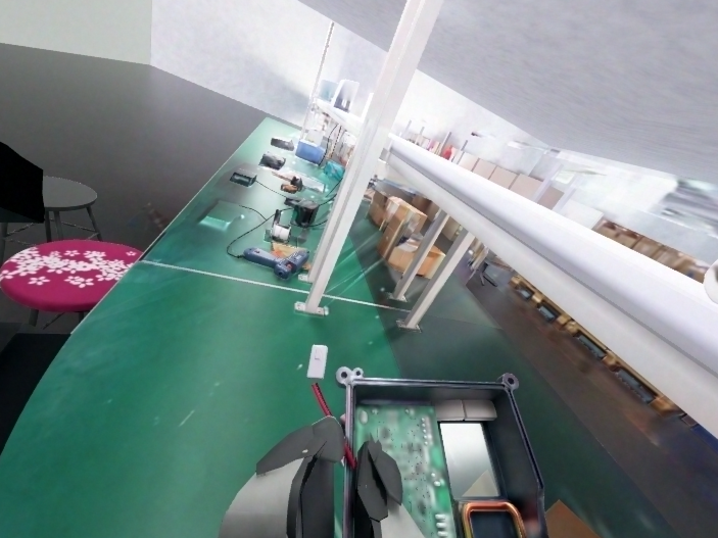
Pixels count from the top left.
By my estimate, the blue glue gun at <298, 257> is 88 cm from the camera.
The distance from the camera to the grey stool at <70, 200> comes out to 128 cm.
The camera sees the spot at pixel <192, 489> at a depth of 37 cm.
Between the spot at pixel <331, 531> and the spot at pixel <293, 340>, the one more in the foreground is the spot at pixel <331, 531>.
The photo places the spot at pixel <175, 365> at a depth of 49 cm.
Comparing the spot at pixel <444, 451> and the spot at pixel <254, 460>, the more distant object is the spot at pixel <254, 460>.
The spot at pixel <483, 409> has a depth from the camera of 14 cm.
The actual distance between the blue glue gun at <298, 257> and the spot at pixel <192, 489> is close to 61 cm.
